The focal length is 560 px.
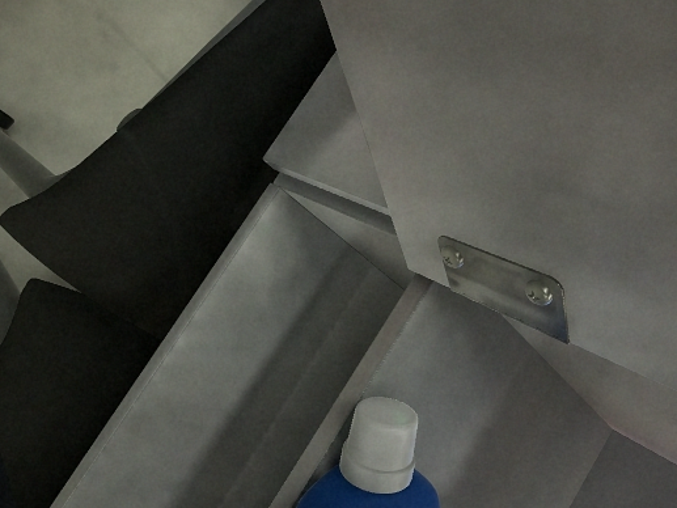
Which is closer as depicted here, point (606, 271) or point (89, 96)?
point (606, 271)

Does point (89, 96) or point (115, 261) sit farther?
point (89, 96)

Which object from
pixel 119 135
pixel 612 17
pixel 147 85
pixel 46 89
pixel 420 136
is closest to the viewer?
pixel 612 17

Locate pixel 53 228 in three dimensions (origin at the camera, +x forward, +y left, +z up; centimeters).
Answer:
(30.0, 14.6, 1.3)

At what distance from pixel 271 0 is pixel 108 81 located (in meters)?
0.461

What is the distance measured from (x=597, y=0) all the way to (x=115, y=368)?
0.323 m

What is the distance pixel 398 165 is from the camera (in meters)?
0.167

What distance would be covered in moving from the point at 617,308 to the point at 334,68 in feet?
0.633

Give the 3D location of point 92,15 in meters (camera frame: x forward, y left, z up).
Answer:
(0.666, 0.277, 0.271)

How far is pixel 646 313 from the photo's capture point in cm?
12.5

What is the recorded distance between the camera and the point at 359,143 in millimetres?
240

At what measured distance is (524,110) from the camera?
0.388 feet

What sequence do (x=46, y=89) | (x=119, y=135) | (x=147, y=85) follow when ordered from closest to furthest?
(x=119, y=135)
(x=46, y=89)
(x=147, y=85)

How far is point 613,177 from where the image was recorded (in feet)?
0.362

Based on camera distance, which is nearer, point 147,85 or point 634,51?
point 634,51

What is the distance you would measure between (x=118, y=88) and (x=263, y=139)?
0.462 metres

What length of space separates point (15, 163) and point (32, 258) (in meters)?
0.385

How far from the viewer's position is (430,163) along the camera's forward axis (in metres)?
0.155

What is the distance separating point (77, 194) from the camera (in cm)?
28.6

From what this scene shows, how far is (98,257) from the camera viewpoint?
0.311 metres

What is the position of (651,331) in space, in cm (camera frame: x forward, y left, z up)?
(12.7, -7.5, -1.9)

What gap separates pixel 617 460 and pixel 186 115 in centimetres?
36.2

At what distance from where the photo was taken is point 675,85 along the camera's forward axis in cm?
9.0
